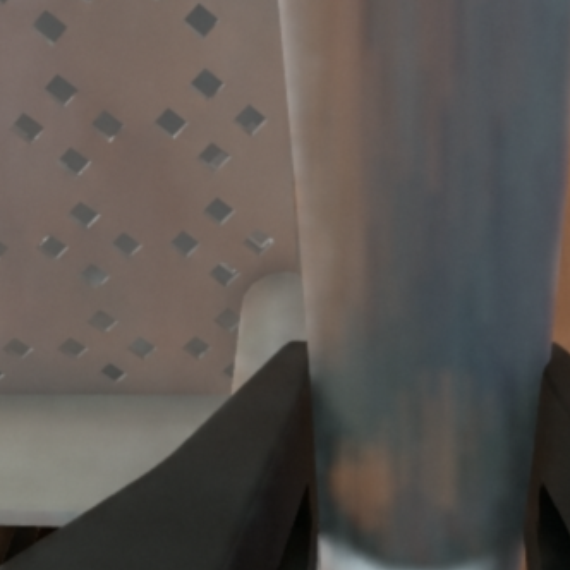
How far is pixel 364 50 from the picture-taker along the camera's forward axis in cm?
6.8

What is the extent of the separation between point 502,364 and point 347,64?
0.029 meters

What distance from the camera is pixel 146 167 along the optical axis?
24.5 centimetres

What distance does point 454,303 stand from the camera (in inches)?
3.06

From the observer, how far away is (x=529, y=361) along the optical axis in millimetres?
85

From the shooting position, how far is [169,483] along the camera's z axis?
6.7 centimetres

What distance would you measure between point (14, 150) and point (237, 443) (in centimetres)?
18.6

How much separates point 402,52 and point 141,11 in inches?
6.57

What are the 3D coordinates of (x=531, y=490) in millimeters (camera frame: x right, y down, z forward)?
(23, 19, 96)

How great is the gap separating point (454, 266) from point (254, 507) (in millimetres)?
24

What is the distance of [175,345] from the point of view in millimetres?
275

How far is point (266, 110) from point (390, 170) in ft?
0.545

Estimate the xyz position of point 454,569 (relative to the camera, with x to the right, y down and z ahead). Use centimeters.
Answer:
(1.6, 2.7, 9.7)

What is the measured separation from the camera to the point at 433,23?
2.58 inches

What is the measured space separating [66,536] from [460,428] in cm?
3.7

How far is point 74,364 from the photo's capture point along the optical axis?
28.0cm

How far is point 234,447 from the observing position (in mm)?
73

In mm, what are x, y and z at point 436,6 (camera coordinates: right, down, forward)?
(10, -18, 65)
